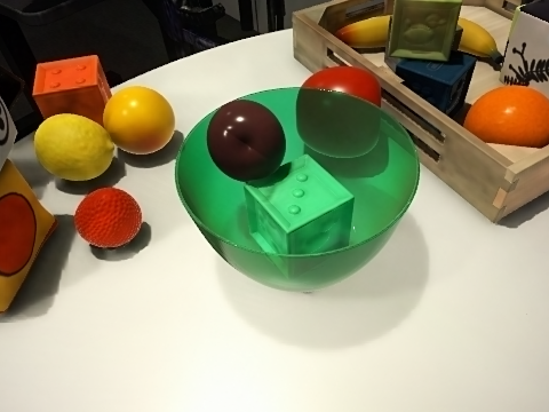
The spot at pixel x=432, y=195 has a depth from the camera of 36.7 cm.
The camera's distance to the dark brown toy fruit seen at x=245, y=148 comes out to 29.3 cm.
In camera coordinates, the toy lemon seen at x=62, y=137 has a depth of 36.4 cm.
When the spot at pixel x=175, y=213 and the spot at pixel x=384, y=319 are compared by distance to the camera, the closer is the spot at pixel x=384, y=319.
